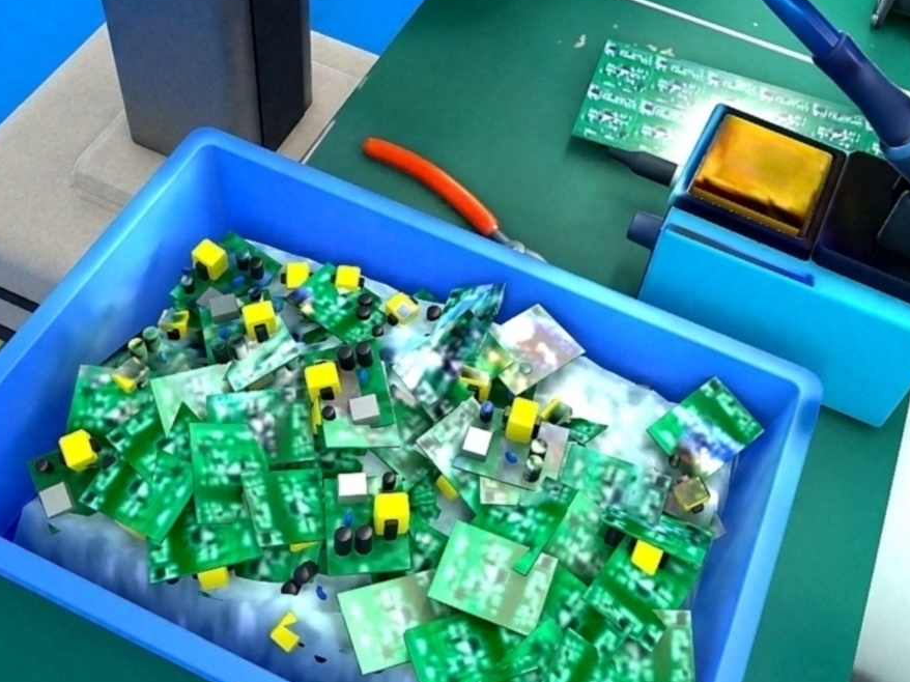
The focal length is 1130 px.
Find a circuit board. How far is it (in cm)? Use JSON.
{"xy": [380, 524], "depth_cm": 49.2}
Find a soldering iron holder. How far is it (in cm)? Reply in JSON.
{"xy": [902, 207], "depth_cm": 54.6}
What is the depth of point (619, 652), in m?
0.473
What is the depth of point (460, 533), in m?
0.492
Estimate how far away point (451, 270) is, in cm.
59.6
